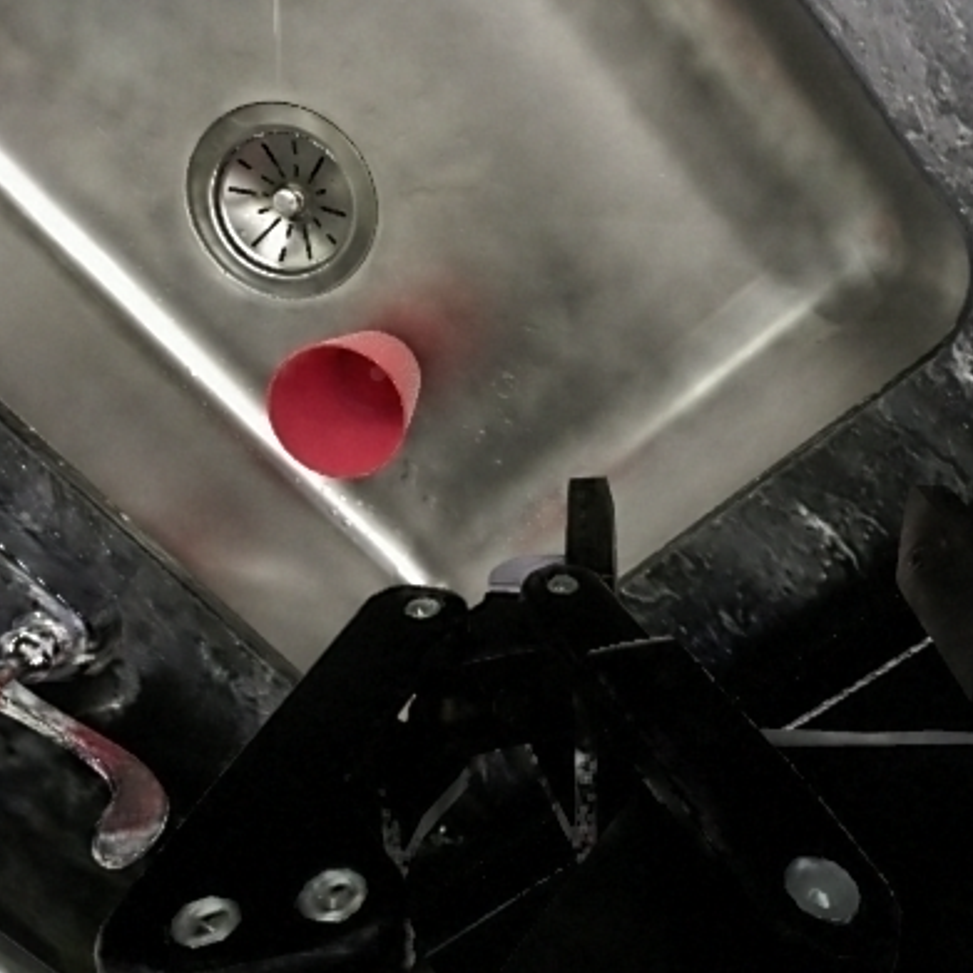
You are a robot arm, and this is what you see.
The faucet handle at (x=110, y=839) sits 344 millimeters from the gripper's fingertips.
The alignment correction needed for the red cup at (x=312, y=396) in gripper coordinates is 196 millimeters left and 88 millimeters down.
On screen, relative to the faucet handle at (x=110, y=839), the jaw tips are higher.
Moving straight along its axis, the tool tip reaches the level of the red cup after 349 millimeters.
